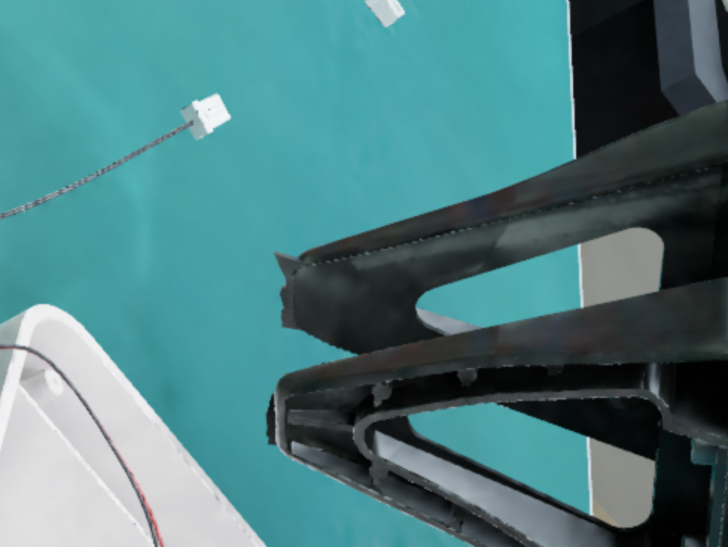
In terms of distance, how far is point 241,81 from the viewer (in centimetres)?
74.9

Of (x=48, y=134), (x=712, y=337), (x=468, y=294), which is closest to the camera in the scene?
(x=712, y=337)

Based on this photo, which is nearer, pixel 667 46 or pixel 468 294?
pixel 468 294

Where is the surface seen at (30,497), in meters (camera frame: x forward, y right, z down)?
(0.512, -0.051, 0.034)

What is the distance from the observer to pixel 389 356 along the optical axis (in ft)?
1.66

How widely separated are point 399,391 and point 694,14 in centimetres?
55.4

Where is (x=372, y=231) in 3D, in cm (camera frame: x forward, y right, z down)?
(53.5, 0.1, -0.7)

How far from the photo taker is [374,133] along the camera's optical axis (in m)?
0.81

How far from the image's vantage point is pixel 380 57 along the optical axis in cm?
83.2

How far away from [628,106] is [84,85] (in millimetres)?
481

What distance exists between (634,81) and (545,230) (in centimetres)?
60.5

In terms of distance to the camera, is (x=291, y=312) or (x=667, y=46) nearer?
(x=291, y=312)

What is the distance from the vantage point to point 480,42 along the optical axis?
904 millimetres

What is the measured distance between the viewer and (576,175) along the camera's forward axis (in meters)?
0.53

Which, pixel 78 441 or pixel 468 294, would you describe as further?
pixel 468 294

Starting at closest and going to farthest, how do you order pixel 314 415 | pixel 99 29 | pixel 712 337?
pixel 712 337 < pixel 314 415 < pixel 99 29

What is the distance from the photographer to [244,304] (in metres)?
0.70

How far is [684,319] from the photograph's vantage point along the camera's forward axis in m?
0.49

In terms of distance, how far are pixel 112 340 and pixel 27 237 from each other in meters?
0.03

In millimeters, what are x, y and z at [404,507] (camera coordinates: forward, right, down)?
(517, 6, 36)

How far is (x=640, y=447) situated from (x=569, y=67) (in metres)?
0.42

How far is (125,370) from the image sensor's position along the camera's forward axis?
63.7cm

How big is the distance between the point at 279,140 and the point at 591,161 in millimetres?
227
